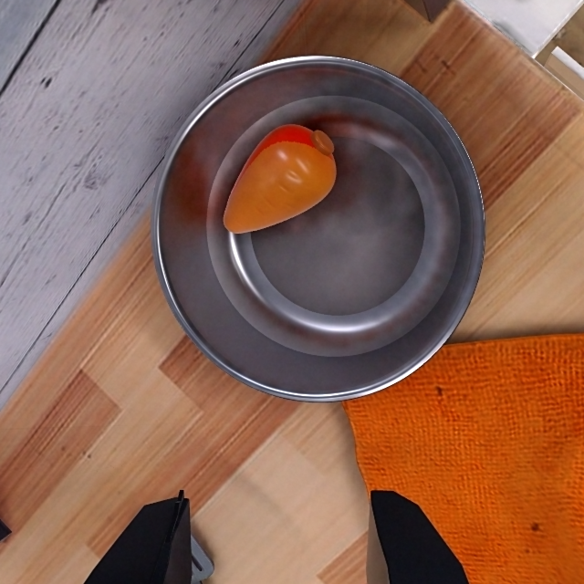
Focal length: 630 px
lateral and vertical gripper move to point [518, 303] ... Right: 0.09 metres, up: 0.02 metres.
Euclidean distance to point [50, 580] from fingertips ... 0.24 metres.
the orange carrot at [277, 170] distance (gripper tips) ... 0.13 metres.
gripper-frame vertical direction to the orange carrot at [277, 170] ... Up.
